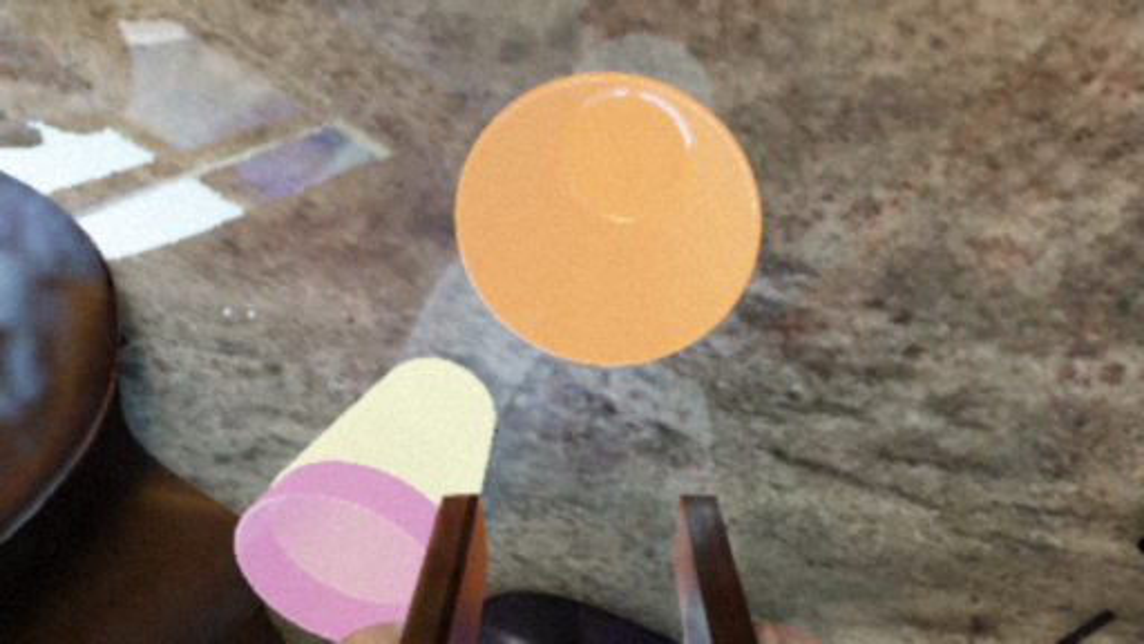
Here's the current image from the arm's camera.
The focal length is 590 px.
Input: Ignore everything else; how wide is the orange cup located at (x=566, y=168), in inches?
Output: 3.0 in.
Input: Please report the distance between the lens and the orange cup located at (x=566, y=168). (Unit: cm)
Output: 22.3 cm.
